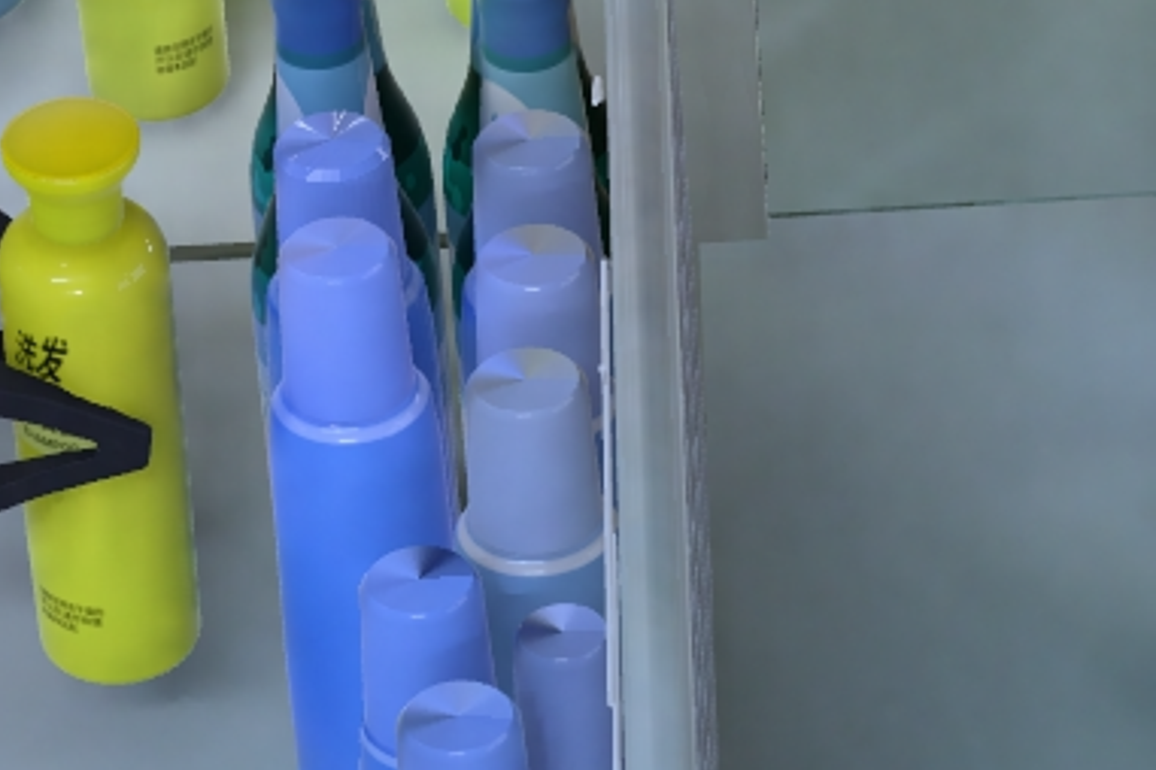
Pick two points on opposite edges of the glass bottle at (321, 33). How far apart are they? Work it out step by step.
True span: about 2.5 cm
Edge pixels: (276, 37), (363, 30)
Span in the image = sqrt((363 - 276)^2 + (37 - 30)^2) = 87 px
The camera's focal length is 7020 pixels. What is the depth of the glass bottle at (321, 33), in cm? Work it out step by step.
Distance = focal length * true span / span in the image = 7020 * 2.5 / 87 = 201.7 cm
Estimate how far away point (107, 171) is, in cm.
199.3
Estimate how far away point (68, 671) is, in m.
2.103
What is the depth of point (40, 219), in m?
2.013
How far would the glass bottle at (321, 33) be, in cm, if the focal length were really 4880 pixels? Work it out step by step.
Distance = focal length * true span / span in the image = 4880 * 2.5 / 87 = 140.2 cm
